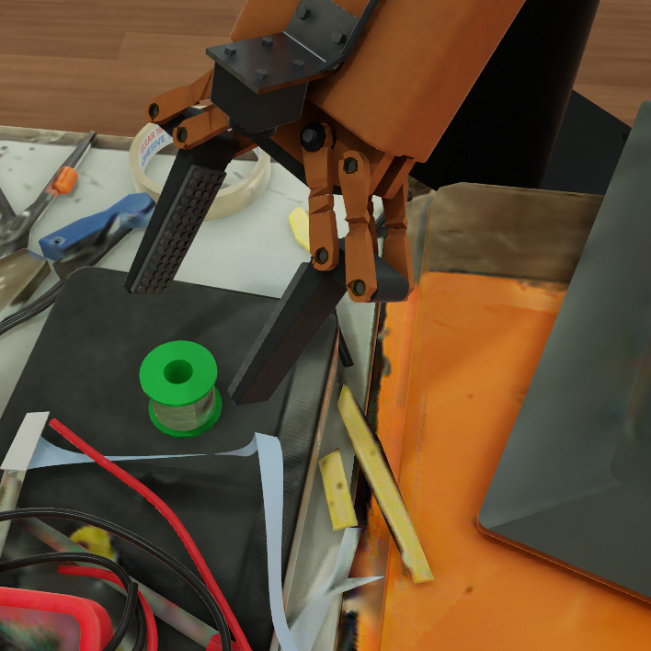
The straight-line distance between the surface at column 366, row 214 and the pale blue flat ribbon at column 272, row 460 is 9.7 centimetres.
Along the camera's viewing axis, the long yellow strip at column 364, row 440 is 42.6 centimetres out.
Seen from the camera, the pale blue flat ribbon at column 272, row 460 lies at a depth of 31.7 centimetres.
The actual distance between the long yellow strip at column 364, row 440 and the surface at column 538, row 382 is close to 9.3 centimetres.
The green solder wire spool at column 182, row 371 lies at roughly 38.3 centimetres from the camera.
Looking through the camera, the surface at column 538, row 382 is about 43.5 centimetres away.
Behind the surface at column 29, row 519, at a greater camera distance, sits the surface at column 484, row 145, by 43.1 centimetres.
